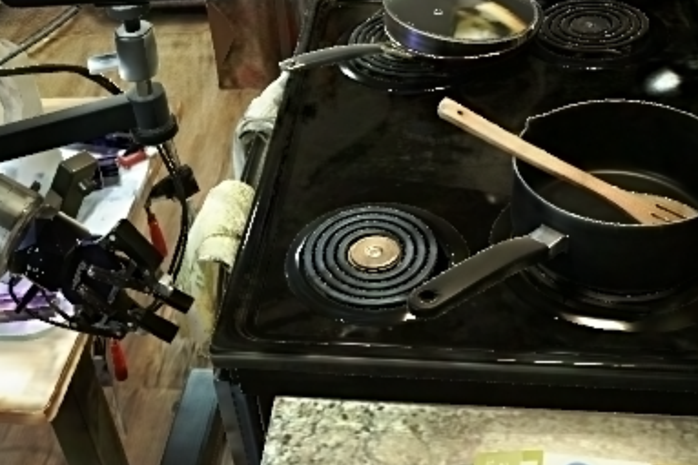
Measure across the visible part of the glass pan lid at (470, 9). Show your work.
True size ≈ 20.4 cm
Opposite edges: (384, 9), (537, 9)
Apparent size = 537 - 384 = 153 px
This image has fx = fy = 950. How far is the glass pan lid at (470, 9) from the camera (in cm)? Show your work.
Depth = focal length × true size / apparent size = 950 × 20.4 / 153 = 126.7 cm
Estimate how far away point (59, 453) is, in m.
2.016
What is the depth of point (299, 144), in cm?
119.7
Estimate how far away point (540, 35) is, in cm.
129.6
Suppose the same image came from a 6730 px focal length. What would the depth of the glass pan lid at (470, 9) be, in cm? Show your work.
Depth = focal length × true size / apparent size = 6730 × 20.4 / 153 = 897.3 cm
